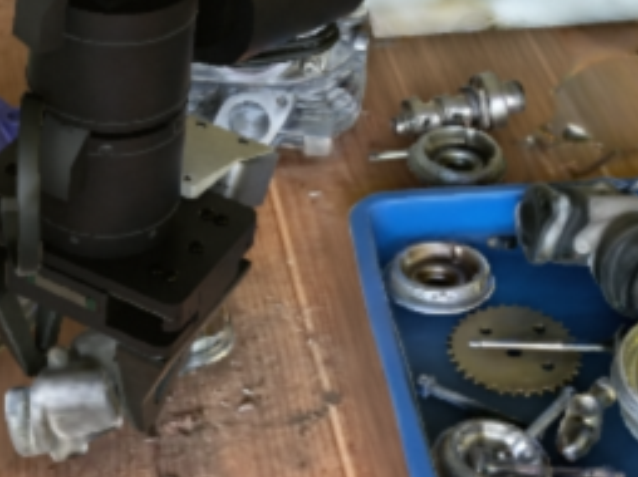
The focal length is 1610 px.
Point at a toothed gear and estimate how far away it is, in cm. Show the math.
Location: (508, 372)
Edge pixels: (450, 350), (570, 350)
Size in the image = 570 - 450 = 120 px
Physical size ≈ 5.1 cm
Distance = focal length · physical size / size in the image = 1610 · 5.1 / 120 = 68.4 cm
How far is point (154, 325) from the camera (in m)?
0.584
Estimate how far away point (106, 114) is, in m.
0.540
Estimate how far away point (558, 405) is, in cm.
66.4
